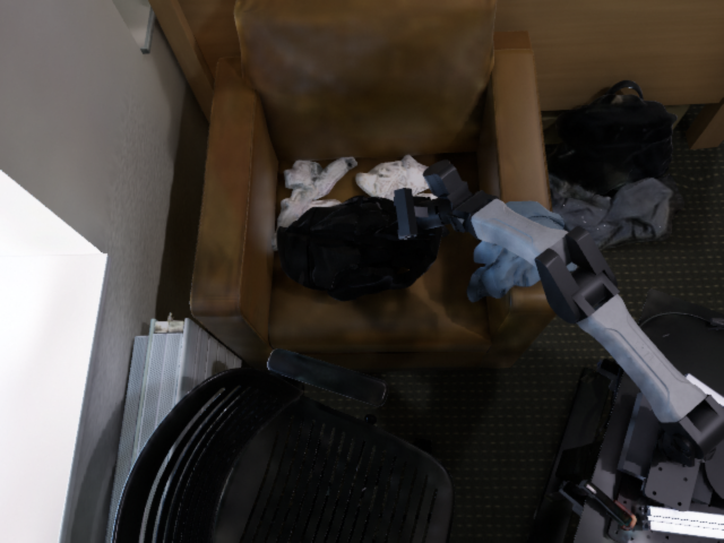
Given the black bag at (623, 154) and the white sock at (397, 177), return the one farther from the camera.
the black bag
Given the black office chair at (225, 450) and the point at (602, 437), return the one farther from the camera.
the point at (602, 437)
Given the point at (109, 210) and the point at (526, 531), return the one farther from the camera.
the point at (526, 531)
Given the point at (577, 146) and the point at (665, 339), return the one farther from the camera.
the point at (577, 146)
